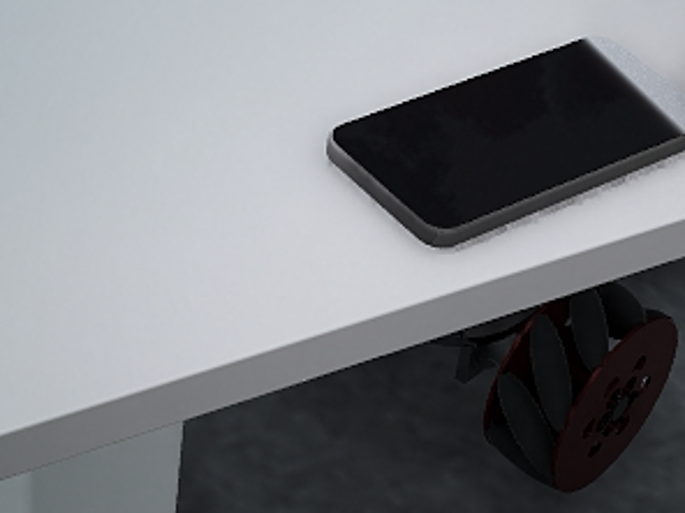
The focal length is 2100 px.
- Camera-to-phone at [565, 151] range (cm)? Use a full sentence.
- In this image, the depth of the phone at [565, 151] is roughly 91.8 cm.
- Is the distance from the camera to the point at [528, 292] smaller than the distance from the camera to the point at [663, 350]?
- yep
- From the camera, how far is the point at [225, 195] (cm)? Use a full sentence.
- In this image, the depth of the point at [225, 195] is roughly 88.4 cm.
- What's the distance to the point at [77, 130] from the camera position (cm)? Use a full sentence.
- Along the camera's viewing axis, the point at [77, 130] is 90.7 cm out.
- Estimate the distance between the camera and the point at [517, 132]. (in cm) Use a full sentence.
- Seen from the camera, the point at [517, 132] lies at a depth of 92.5 cm.
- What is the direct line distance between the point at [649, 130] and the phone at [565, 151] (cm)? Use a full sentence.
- A straight line from the point at [649, 130] to the phone at [565, 151] would be 4.6 cm long.
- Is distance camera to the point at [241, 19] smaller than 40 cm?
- nope
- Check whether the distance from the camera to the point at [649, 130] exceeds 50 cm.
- yep
